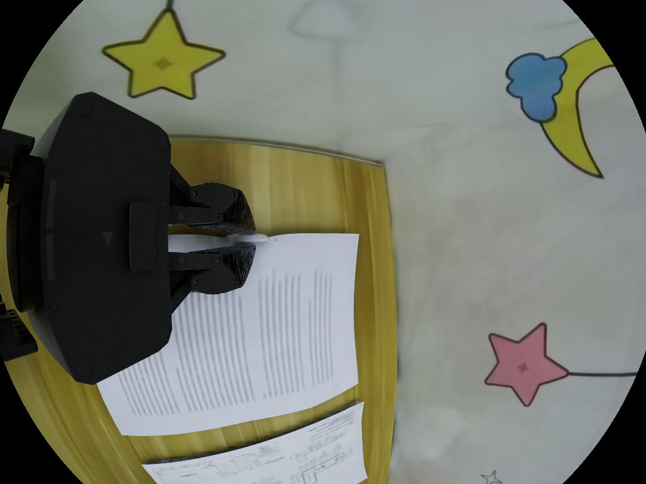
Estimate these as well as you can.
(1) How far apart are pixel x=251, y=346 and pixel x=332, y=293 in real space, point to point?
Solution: 4.1 inches
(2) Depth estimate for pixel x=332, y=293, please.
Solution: 9.9 inches
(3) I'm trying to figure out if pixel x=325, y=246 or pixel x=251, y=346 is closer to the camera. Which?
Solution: pixel x=251, y=346
